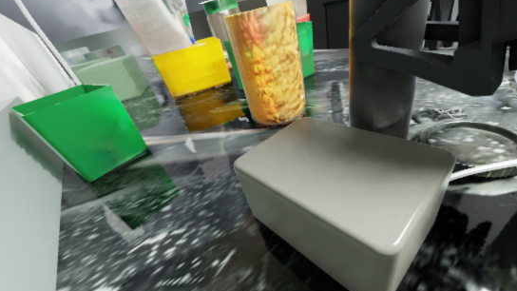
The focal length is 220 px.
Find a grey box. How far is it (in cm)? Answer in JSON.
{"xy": [347, 204], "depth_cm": 9.5}
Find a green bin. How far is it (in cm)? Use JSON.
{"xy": [106, 139], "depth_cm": 26.0}
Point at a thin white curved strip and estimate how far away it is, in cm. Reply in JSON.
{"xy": [482, 169], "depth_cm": 14.6}
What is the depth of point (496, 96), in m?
0.235
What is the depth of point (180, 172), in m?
0.239
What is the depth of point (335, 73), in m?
0.407
